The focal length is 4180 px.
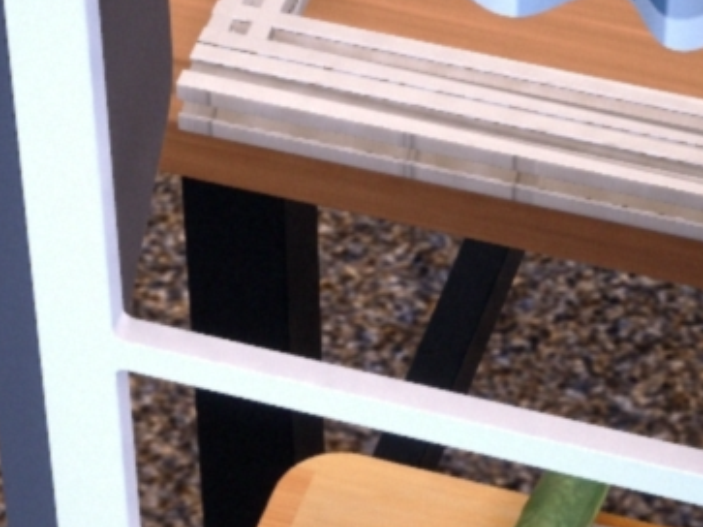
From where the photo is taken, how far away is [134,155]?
2.536 feet

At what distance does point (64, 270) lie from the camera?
0.72 metres

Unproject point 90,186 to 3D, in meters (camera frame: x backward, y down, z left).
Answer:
(-0.706, -0.013, 0.044)

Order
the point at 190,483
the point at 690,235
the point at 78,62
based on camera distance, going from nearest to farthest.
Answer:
1. the point at 78,62
2. the point at 690,235
3. the point at 190,483

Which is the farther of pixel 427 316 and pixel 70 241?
pixel 427 316

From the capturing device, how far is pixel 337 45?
1.28 m

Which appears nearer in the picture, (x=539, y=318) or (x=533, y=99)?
(x=533, y=99)

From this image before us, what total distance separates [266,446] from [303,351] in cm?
3.9

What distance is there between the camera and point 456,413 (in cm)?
71.9

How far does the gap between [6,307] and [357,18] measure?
583mm

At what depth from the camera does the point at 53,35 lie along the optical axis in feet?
2.24

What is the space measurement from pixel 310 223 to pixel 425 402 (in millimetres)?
658

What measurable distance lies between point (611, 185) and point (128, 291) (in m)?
0.46

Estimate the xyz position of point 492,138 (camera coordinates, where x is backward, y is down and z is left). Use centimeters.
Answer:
(-124.1, -3.7, -4.2)

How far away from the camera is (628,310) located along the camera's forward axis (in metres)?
1.95

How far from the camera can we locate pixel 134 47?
2.487 feet

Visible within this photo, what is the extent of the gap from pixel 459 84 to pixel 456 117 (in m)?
0.01

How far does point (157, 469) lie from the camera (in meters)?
1.88

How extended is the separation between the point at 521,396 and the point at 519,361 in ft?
0.07

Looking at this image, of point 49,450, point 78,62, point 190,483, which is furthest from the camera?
point 190,483

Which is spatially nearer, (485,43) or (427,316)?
(485,43)

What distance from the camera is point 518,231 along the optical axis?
4.152 ft

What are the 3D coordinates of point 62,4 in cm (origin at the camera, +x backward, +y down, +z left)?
(-67.8, -4.2, 4.7)
